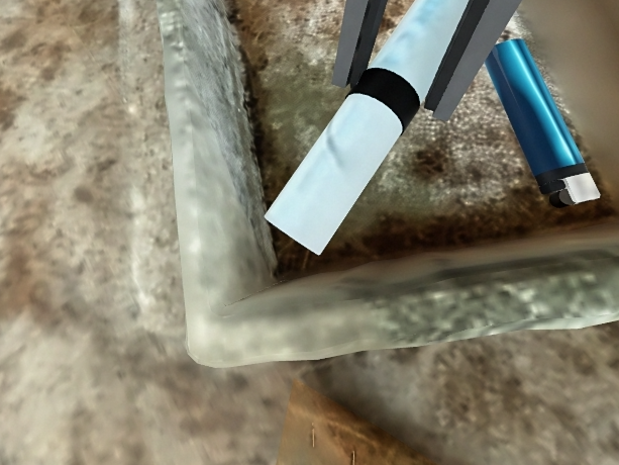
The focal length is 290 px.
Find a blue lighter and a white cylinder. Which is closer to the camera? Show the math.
Blue lighter: at (535, 121), depth ≈ 12.5 cm
White cylinder: at (384, 91), depth ≈ 7.6 cm
Depths: 7.6 < 12.5
Closer: white cylinder
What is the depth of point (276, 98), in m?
0.160
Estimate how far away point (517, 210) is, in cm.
12.6
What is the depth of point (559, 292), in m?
0.072
